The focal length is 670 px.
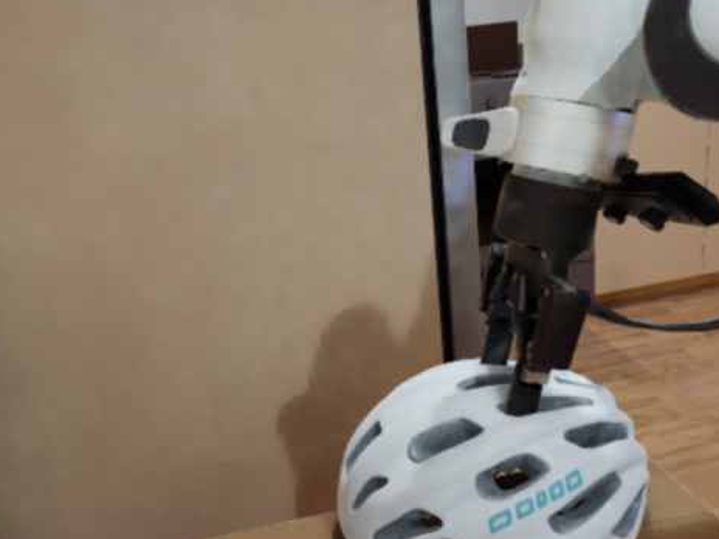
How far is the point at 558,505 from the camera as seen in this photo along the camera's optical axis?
1.477 ft

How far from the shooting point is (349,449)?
54.6 cm

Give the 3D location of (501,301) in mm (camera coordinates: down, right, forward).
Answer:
(25, 113, 536)

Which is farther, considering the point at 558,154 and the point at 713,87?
the point at 558,154

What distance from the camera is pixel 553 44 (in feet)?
1.456

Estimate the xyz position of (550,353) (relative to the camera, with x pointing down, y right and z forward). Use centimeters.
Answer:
(5.7, 12.9, 45.4)

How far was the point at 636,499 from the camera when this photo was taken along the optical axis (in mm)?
505

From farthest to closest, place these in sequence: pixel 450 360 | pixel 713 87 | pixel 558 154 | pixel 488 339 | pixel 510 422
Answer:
pixel 450 360
pixel 488 339
pixel 510 422
pixel 558 154
pixel 713 87

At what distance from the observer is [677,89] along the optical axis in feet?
1.180

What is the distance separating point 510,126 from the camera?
468 mm

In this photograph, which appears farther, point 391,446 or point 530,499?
point 391,446

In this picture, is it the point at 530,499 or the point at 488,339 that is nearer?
the point at 530,499

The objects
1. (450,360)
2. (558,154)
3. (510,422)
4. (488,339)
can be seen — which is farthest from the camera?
(450,360)

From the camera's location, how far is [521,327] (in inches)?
18.96

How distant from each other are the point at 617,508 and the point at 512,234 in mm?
203

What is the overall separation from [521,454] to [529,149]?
0.684 feet

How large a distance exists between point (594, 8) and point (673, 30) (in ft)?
0.303

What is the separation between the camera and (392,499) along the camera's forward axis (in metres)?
0.471

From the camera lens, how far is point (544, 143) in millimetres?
450

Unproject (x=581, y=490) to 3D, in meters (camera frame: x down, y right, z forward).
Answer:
(0.149, 0.151, 0.457)

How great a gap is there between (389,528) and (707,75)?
35.2 cm

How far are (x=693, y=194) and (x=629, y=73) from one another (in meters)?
0.090

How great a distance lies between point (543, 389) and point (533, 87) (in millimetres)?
223
